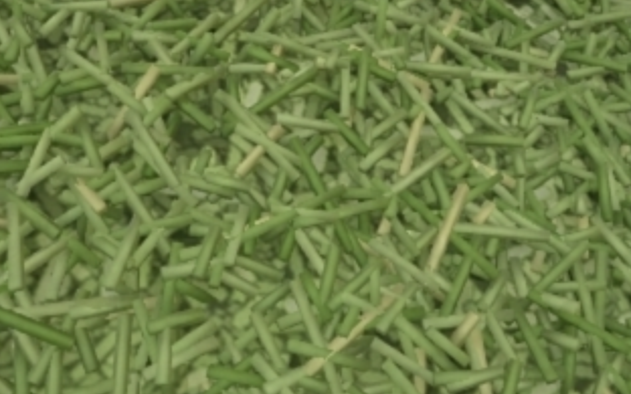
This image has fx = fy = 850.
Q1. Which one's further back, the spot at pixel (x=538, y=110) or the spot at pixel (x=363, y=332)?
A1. spot at pixel (x=538, y=110)

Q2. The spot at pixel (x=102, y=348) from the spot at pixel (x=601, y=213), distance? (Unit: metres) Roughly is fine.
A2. 0.07

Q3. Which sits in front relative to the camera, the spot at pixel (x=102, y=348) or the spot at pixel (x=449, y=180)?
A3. spot at pixel (x=102, y=348)

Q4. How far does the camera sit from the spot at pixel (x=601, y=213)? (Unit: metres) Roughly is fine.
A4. 0.12

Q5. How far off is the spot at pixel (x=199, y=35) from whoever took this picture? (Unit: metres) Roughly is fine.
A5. 0.12

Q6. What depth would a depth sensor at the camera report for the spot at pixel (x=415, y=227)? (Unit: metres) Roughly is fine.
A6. 0.12

